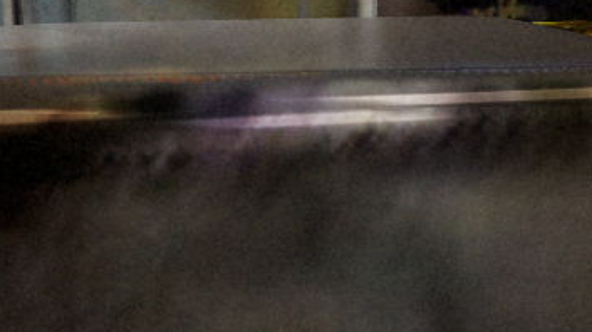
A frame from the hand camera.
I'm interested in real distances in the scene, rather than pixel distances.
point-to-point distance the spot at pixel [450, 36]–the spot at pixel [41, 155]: 17 centimetres
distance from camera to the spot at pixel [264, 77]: 22 centimetres
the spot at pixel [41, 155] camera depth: 21 centimetres
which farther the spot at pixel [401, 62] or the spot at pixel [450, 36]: the spot at pixel [450, 36]
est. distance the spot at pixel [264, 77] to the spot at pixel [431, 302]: 7 centimetres
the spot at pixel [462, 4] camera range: 101 centimetres
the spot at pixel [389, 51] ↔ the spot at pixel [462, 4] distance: 77 centimetres
